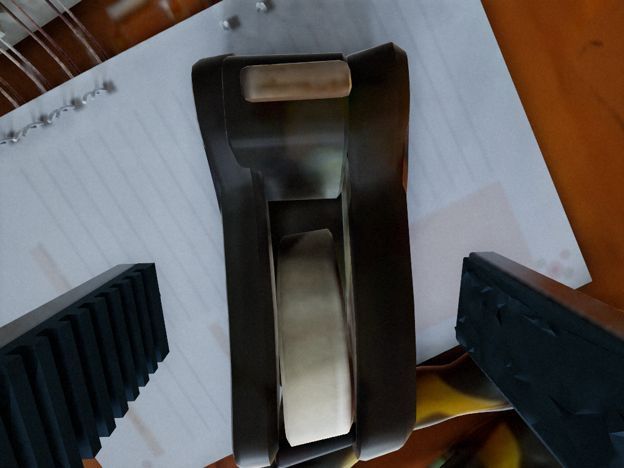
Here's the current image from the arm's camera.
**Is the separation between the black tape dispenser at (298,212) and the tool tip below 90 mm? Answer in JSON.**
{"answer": true}

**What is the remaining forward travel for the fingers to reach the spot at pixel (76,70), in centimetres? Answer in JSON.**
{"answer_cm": 6.3}

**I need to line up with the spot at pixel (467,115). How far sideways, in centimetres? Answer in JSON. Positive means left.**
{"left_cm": -5.7}

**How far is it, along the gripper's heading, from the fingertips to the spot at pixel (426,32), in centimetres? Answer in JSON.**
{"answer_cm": 4.9}

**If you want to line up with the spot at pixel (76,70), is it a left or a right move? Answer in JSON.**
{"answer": "left"}

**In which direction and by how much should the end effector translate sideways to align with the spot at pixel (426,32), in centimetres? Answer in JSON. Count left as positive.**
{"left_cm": -4.1}

